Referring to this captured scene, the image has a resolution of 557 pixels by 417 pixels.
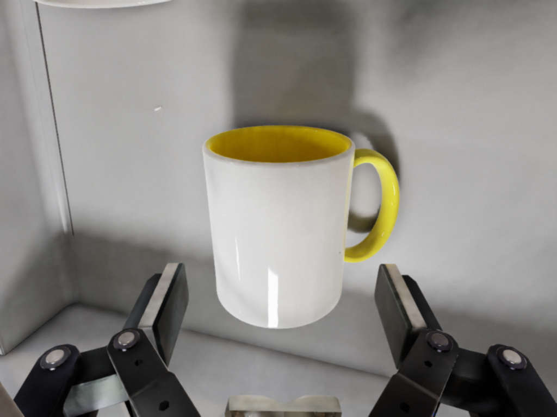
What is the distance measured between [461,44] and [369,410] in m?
0.266

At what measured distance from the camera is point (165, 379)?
0.298ft

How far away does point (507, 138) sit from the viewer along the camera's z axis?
0.204m

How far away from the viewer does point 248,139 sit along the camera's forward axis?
21.7 cm

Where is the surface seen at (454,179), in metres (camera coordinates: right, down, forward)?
(0.113, -0.018, 0.220)

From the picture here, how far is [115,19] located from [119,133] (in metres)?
0.073

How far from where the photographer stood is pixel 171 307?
0.129m

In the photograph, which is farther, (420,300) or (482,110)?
(482,110)

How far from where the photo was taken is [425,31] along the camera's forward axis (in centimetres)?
18.8

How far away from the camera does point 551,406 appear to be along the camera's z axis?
8.9 cm

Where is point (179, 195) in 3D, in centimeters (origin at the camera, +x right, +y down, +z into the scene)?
(-7.5, -1.0, 25.9)

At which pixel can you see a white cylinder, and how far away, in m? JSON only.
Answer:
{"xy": [268, 261], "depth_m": 0.172}

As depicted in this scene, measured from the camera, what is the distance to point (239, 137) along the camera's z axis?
0.699ft

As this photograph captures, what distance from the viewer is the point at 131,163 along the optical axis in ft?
0.835

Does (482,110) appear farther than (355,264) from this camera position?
No

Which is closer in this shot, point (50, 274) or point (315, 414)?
point (315, 414)

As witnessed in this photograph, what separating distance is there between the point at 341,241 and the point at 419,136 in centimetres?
8.6

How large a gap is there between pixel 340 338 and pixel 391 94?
0.201 m
